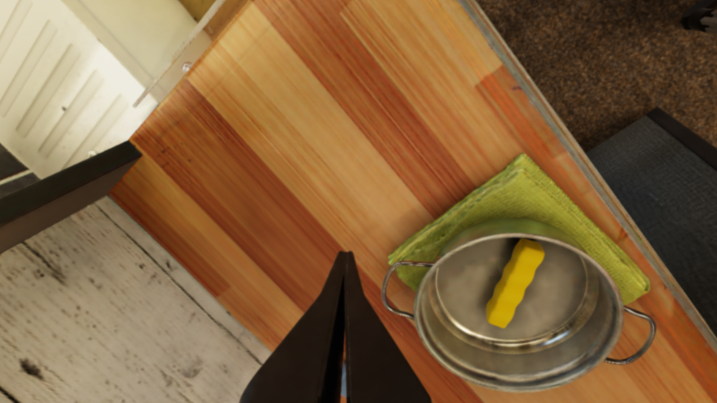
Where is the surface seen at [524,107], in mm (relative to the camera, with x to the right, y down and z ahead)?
(80, -45, 207)

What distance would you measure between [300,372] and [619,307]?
0.157m

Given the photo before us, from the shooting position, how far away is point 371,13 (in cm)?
20.5

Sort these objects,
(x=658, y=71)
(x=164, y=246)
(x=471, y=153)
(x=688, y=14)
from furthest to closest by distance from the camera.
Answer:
(x=658, y=71), (x=688, y=14), (x=164, y=246), (x=471, y=153)

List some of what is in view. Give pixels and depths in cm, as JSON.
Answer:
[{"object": "yellow wavy stick", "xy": [529, 255], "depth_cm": 21.4}, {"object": "silver metal pot", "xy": [582, 314], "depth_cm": 23.5}]

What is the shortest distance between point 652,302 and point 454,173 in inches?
5.14

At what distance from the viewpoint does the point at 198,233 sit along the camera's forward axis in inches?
11.38

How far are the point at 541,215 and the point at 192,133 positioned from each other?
20.1cm

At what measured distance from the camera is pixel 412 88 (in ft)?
0.706

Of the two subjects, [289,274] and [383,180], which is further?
[289,274]

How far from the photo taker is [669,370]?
0.250 meters

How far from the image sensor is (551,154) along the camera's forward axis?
213 mm

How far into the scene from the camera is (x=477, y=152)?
221 mm

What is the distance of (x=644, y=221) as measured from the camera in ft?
1.662

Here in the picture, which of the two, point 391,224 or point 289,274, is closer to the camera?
point 391,224

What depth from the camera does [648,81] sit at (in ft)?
2.113

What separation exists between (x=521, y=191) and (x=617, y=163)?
0.510m

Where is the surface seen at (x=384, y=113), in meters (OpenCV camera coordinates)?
(0.013, -0.046, 0.224)
